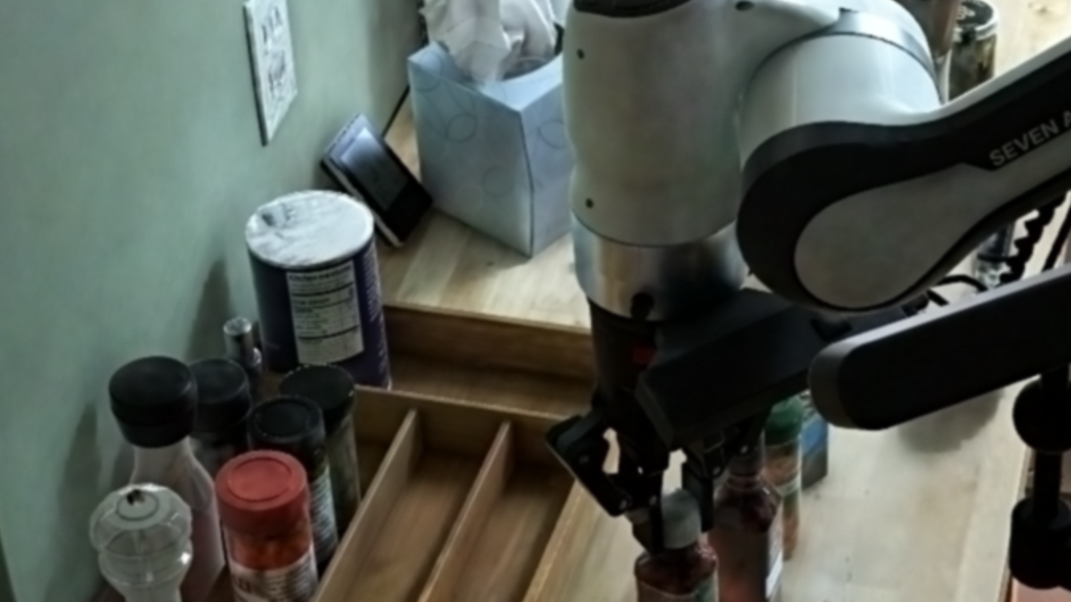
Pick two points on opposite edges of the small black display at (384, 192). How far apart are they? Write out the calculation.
True size ≈ 9.0 cm
Endpoints: (336, 135), (414, 228)
Apparent size = √((414 − 336)² + (228 − 135)²) = 121 px
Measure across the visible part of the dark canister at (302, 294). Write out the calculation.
True size ≈ 8.2 cm
Endpoints: (256, 299), (379, 286)
Apparent size = √((379 − 256)² + (299 − 286)²) = 124 px
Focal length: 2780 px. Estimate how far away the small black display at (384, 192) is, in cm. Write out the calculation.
Depth = focal length × true size ÷ apparent size = 2780 × 9.0 ÷ 121 = 206.8 cm
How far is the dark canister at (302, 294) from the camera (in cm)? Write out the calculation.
Depth = focal length × true size ÷ apparent size = 2780 × 8.2 ÷ 124 = 183.8 cm
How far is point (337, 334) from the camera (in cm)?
183.0
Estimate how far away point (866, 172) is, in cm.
121.0
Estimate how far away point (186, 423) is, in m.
1.646
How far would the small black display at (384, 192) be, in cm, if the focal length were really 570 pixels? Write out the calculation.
Depth = focal length × true size ÷ apparent size = 570 × 9.0 ÷ 121 = 42.4 cm
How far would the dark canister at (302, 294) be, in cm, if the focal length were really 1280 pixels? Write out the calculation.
Depth = focal length × true size ÷ apparent size = 1280 × 8.2 ÷ 124 = 84.6 cm
